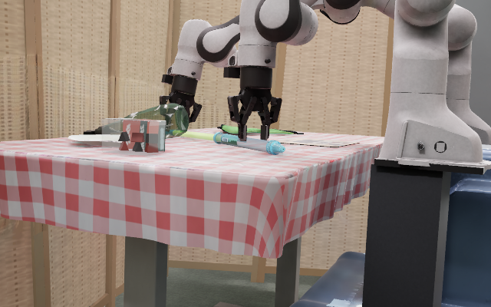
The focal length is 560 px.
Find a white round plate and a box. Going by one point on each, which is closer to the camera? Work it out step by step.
White round plate: at (88, 137), depth ≈ 137.0 cm
Box: at (126, 136), depth ≈ 110.4 cm
Comparison: 110.4 < 137.0
Closer to the camera: box
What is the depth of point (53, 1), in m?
1.76
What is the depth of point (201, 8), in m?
2.53
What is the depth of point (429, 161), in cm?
108.1
